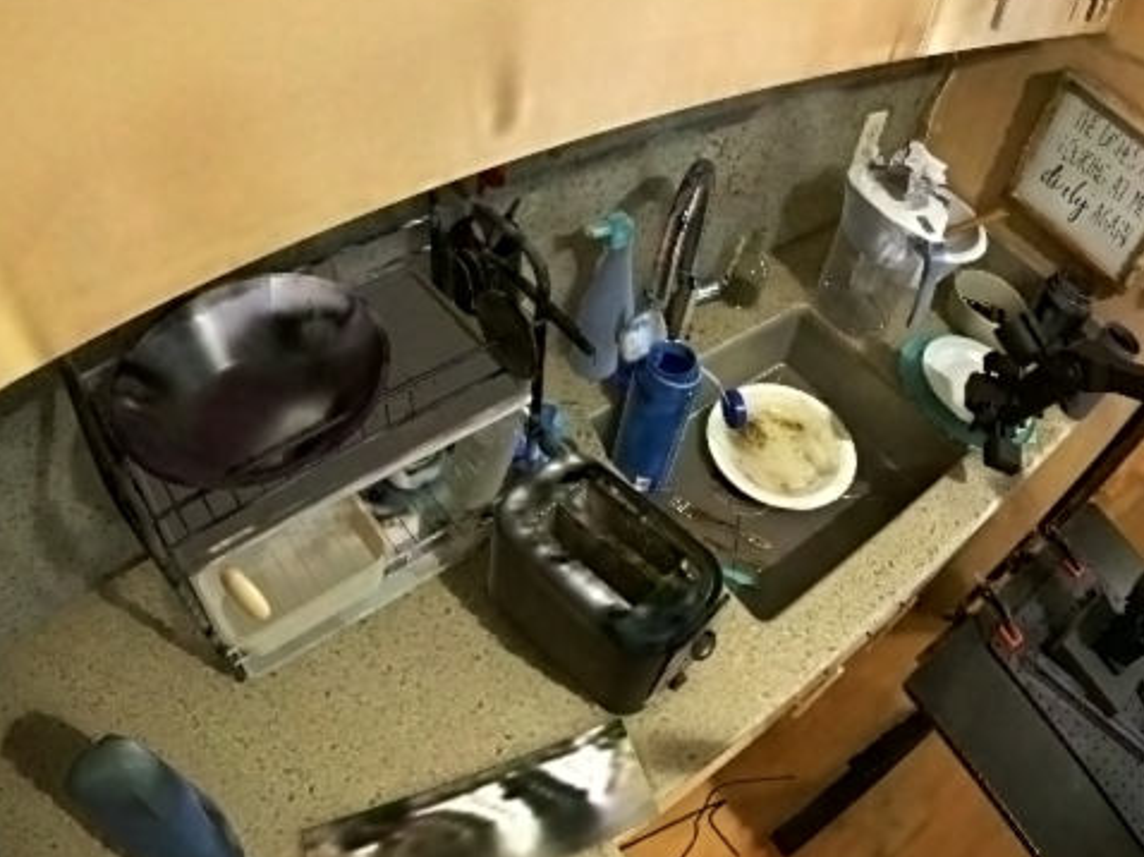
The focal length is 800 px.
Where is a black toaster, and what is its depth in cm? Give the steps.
Pixel: (587, 544)
Edge pixels: (513, 488), (690, 665)
Size in pixels = √((690 - 513)² + (665 - 488)²) = 250 px
Actual size ≈ 26.9 cm
Depth = focal length × actual size / size in pixels = 800 × 26.9 / 250 = 86.1 cm
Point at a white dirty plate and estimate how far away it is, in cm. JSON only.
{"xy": [779, 451], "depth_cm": 131.8}
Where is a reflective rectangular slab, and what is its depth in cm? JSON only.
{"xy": [537, 817], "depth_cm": 81.9}
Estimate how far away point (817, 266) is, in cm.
136.1
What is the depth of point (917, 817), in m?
1.69
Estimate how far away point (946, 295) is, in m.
1.35
